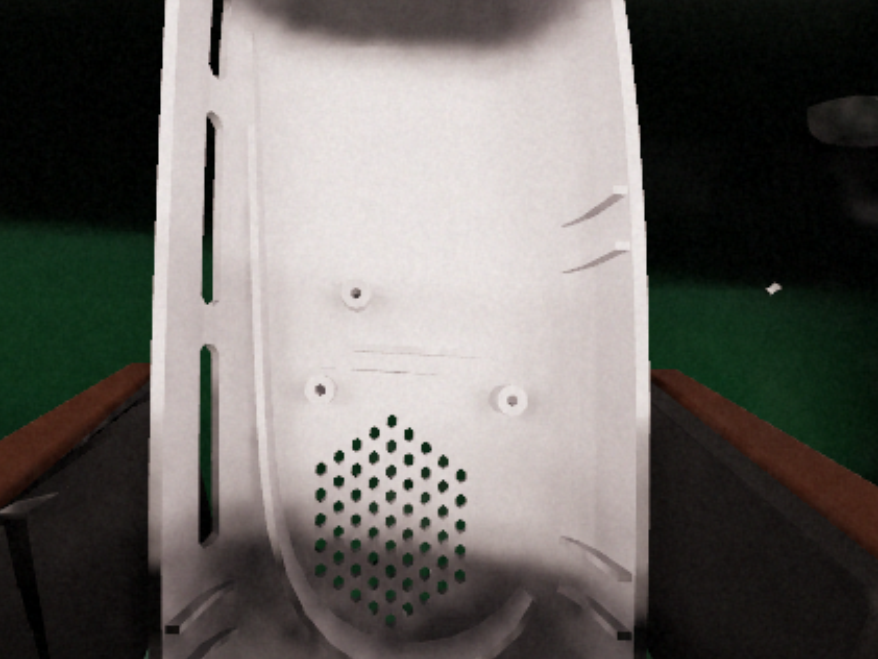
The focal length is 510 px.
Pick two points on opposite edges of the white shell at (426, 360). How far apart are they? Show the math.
Actual size ≈ 5.3 cm
Endpoints: (152, 360), (648, 360)
Apparent size = 648 − 152 = 496 px
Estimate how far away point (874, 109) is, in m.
0.191
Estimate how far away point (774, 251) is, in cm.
21.2
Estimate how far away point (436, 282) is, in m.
0.073
